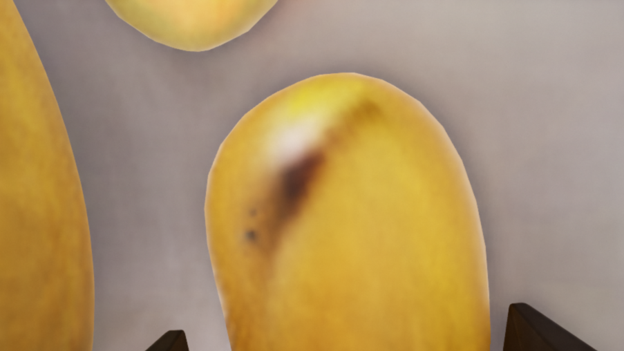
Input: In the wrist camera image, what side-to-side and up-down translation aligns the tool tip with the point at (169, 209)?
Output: Correction is 4.2 centimetres to the left and 0.6 centimetres up.
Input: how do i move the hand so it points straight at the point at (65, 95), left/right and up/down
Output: Roughly 6.6 centimetres to the left and 3.1 centimetres up.
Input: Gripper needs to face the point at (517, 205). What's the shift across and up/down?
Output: Needs 3.5 centimetres to the right and 1.9 centimetres up to point at the point at (517, 205).
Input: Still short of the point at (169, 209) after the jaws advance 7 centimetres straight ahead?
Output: no
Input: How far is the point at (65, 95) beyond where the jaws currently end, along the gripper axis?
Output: 5.4 centimetres more.
